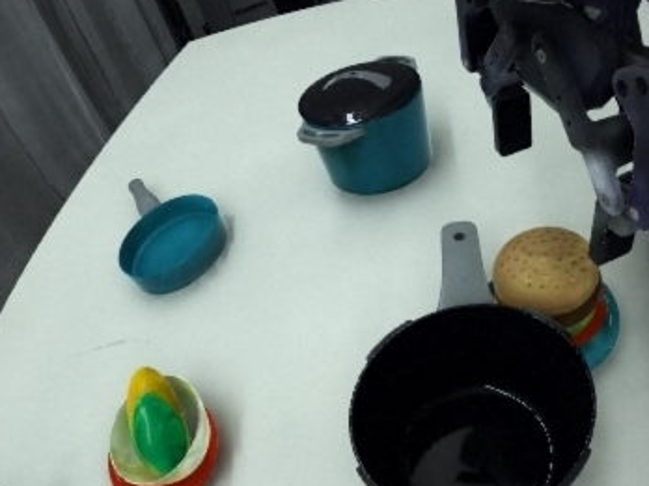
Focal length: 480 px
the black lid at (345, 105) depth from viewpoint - 0.395 meters.
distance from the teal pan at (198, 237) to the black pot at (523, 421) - 0.348 meters.
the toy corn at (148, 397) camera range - 0.284 meters.
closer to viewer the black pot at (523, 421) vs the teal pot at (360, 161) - The black pot.
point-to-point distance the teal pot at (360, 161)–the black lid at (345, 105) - 0.050 meters.
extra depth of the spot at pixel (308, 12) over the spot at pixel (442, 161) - 0.450 meters.
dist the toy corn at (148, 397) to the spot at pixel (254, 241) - 0.200 meters.
